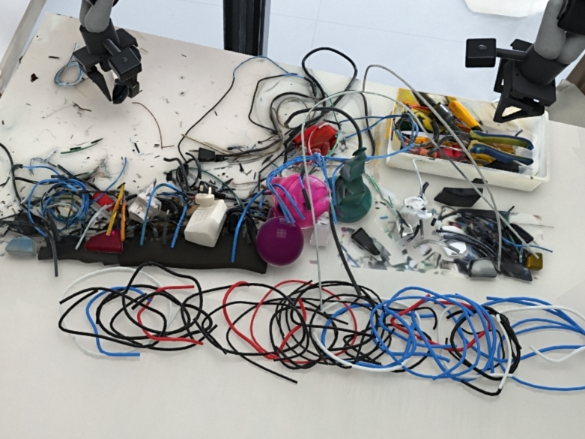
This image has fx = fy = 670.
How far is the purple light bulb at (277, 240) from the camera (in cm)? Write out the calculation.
Actual size ≈ 7.9 cm
Endpoints: (260, 227), (300, 256)
Apparent size = √((300 - 260)² + (256 - 227)²) = 49 px
Depth = focal length · actual size / apparent size = 670 · 7.9 / 49 = 108.0 cm
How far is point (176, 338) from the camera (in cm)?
103.1
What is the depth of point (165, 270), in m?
1.118
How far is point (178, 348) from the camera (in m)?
1.054
